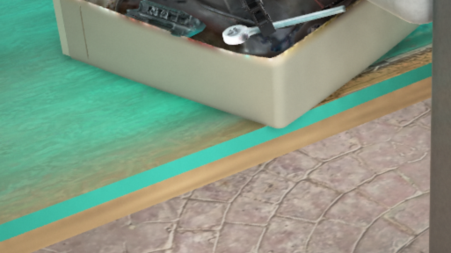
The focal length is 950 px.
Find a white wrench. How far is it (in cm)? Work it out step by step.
Pixel: (244, 32)
Opposite edges: (223, 37), (260, 30)
Size in pixels = √((260 − 223)² + (37 − 30)²) = 38 px
Physical size ≈ 4.9 cm
Distance = focal length × physical size / size in pixels = 950 × 4.9 / 38 = 122.5 cm
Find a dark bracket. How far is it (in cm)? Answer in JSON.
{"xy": [185, 22], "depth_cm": 130.7}
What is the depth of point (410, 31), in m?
1.50
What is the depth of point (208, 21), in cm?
131.9
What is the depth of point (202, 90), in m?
1.33
